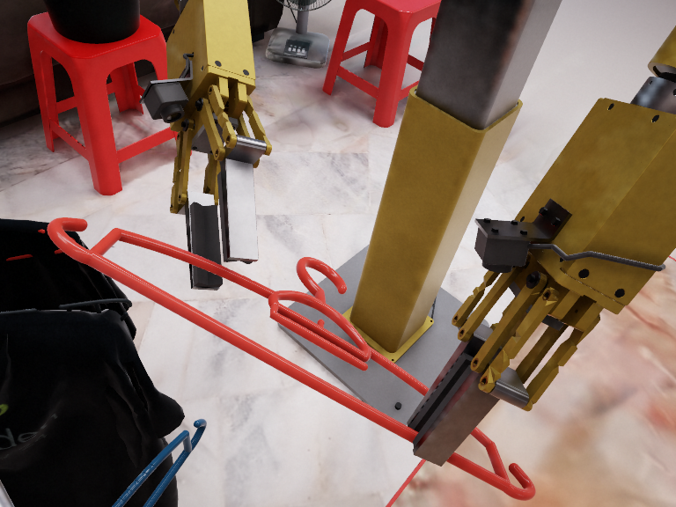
what depth is the black hanger at [90, 303] at
Answer:
61.1 cm
what depth is the spot at [544, 306] at
Answer:
27.9 cm
what depth is the red plastic stool at [99, 62] at
Answer:
145.2 cm
what depth is the spot at [422, 313] at
Answer:
139.3 cm
